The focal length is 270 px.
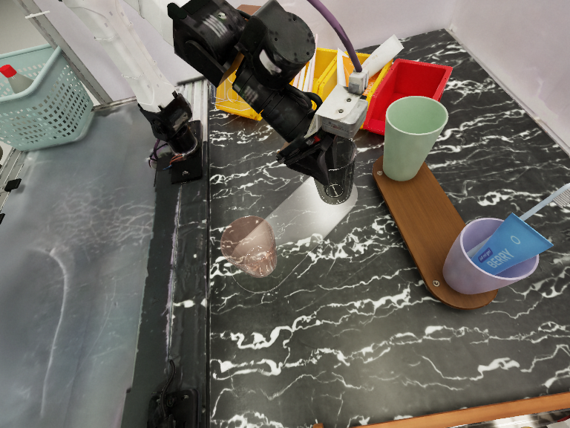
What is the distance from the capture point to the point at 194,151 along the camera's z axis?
0.66 m

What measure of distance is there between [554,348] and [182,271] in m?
0.58

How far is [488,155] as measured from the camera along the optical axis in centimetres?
54.0

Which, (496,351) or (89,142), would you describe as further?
(89,142)

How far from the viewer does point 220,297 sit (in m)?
0.47

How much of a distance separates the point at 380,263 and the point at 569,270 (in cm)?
27.3

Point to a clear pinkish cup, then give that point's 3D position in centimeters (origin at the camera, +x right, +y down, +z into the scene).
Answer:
(246, 232), at (-6.6, 3.2, 46.5)

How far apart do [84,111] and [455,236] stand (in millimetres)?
1011

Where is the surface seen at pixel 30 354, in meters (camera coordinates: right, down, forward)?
(-0.444, 0.244, 0.476)

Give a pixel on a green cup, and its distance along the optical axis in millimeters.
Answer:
[406,137], 405 millimeters

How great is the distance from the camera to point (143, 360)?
44.0cm

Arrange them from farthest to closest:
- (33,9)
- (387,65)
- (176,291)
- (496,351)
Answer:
(33,9)
(387,65)
(176,291)
(496,351)

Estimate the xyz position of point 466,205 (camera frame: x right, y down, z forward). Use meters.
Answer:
(0.327, -0.015, 0.493)

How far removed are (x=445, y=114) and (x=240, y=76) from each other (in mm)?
303

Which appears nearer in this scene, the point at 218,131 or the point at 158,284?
the point at 158,284

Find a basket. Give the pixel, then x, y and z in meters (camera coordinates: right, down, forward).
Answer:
(33, 56), at (-0.711, -0.445, 0.770)

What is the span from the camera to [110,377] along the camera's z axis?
435 mm

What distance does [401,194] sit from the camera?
492 mm

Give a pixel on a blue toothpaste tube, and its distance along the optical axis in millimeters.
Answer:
[514, 251], 297 millimeters

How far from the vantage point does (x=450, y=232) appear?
441mm

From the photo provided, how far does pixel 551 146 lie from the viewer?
1.733 feet

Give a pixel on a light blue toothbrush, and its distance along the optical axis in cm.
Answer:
(563,197), 27.5 cm
